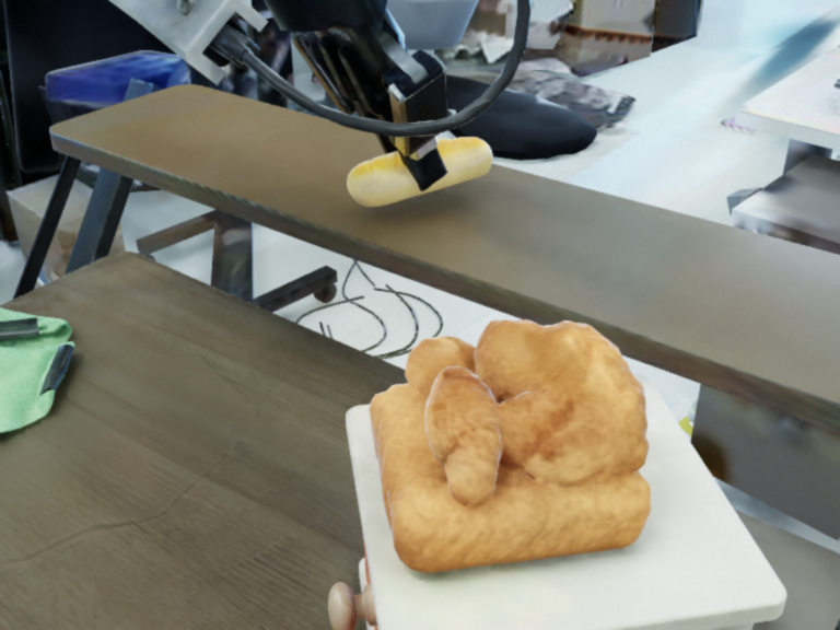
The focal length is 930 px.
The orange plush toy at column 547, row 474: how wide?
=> The width of the orange plush toy at column 547, row 474 is 10.6 centimeters.
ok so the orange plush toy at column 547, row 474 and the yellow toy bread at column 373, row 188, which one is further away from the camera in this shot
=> For the orange plush toy at column 547, row 474 versus the yellow toy bread at column 373, row 188, the deeper object is the yellow toy bread.
